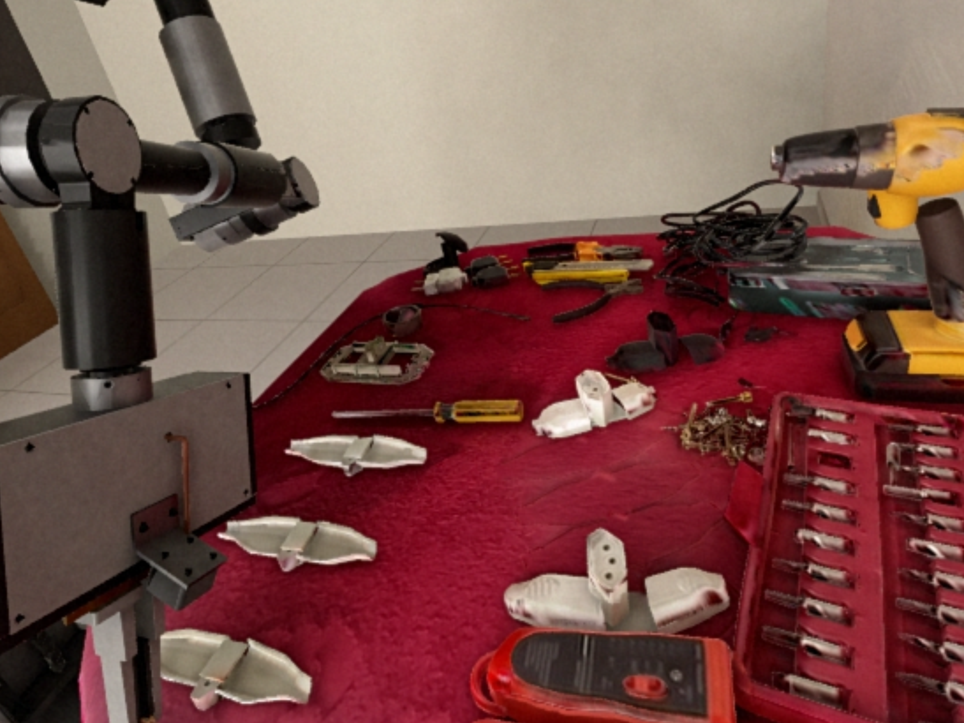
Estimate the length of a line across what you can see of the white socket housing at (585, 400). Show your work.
Physical size ≈ 8.8 cm
Edge pixels: (541, 413), (643, 385)
Apparent size = √((643 − 541)² + (413 − 385)²) = 106 px
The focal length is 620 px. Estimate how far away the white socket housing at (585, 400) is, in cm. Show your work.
Distance = focal length × physical size ÷ apparent size = 620 × 8.8 ÷ 106 = 51.5 cm
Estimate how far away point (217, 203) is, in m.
0.488
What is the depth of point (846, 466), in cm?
40.9
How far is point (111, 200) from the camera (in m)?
0.319
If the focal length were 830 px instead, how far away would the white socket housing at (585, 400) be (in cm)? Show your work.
Distance = focal length × physical size ÷ apparent size = 830 × 8.8 ÷ 106 = 68.9 cm
